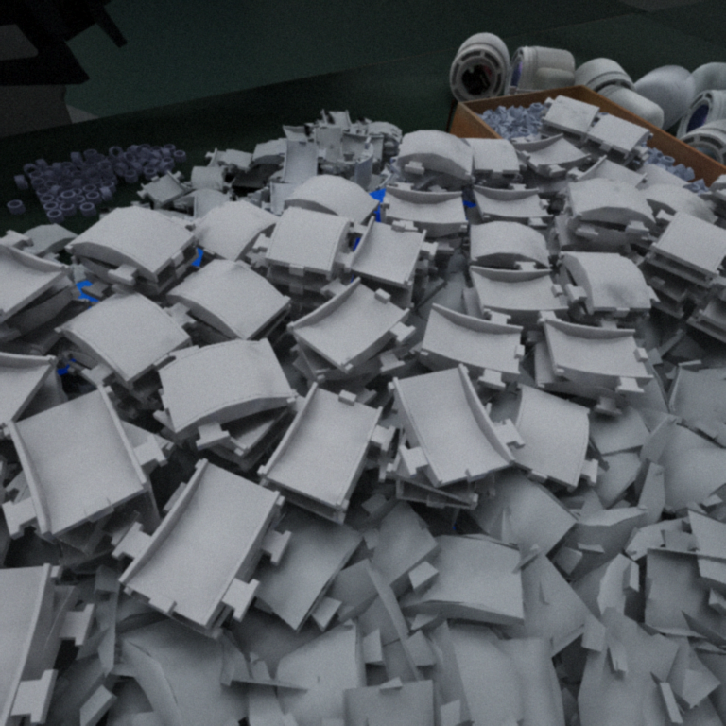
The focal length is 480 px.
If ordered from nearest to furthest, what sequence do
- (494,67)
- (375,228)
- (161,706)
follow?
(161,706) < (375,228) < (494,67)

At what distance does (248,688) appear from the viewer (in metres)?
0.105

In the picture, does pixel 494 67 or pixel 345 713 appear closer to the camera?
pixel 345 713

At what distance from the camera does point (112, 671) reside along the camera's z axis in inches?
3.75

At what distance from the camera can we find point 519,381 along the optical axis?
166mm

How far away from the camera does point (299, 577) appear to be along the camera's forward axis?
0.115 metres

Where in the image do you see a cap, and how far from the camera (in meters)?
(237, 317), 0.136 meters

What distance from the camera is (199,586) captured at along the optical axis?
10.2 centimetres

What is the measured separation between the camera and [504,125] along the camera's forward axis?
344 millimetres

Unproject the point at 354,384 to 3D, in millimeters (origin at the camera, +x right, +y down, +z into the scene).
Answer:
(-2, 6, 143)

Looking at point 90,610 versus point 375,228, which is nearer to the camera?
point 90,610

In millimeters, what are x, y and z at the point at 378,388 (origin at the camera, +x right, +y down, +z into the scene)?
(5, 9, 158)

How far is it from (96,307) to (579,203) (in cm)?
17.1

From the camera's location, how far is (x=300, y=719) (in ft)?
0.330

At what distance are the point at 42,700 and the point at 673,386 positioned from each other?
19.5 centimetres

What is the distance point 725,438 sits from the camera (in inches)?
6.15

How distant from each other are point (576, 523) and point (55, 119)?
95.3 centimetres

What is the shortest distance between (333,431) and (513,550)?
0.188 feet
